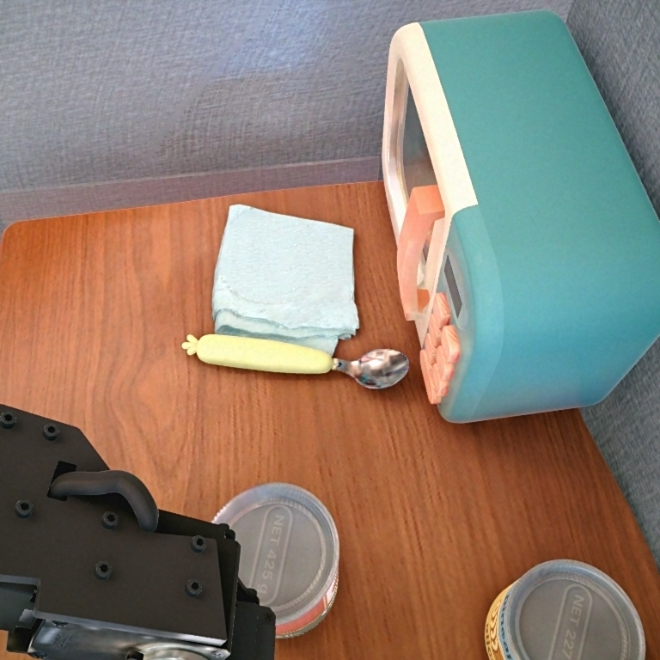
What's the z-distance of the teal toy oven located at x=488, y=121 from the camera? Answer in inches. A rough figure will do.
Roughly 14 inches
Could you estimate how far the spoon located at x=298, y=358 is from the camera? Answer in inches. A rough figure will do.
Roughly 18 inches
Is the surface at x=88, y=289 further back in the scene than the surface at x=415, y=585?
Yes
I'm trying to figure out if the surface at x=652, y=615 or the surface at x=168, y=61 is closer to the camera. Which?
The surface at x=652, y=615
